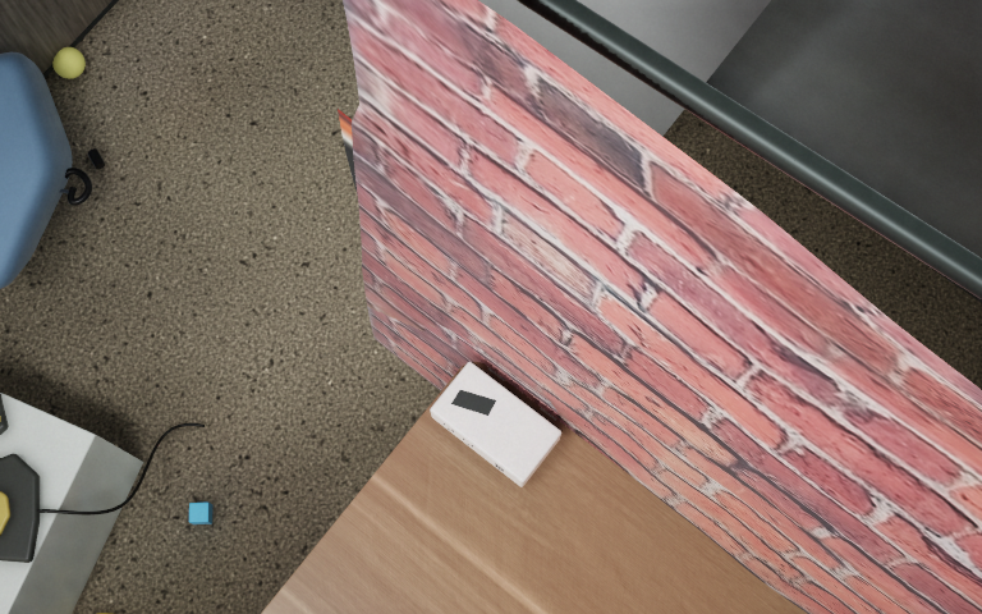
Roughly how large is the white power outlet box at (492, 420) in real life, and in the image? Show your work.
True span ≈ 14.0 cm
Opposite edges: (448, 386), (543, 460)
Span in the image = √((543 − 448)² + (460 − 386)²) = 120 px
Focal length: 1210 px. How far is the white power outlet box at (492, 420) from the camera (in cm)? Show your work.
Distance = focal length × true span ÷ span in the image = 1210 × 14.0 ÷ 120 = 141.2 cm
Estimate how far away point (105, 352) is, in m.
2.425
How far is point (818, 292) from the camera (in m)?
0.720
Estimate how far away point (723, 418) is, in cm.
104.1
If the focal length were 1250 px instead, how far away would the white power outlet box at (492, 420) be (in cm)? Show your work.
Distance = focal length × true span ÷ span in the image = 1250 × 14.0 ÷ 120 = 145.8 cm
